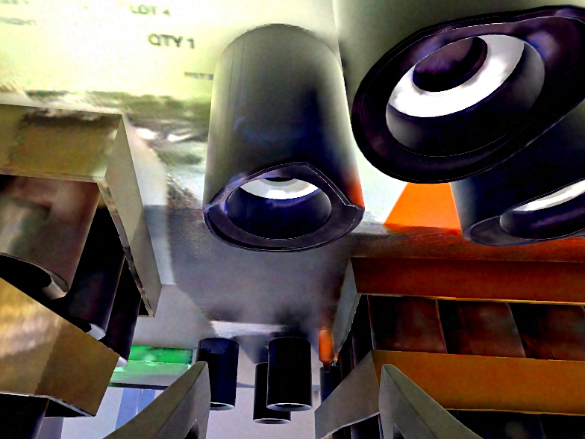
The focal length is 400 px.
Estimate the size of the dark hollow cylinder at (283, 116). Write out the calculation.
Actual size: about 14.2 cm
Opposite edges: (283, 26), (283, 252)
Size in pixels = 252 - 26 = 226 px
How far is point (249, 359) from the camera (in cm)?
90.1
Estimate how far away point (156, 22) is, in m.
0.26
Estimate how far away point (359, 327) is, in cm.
60.3
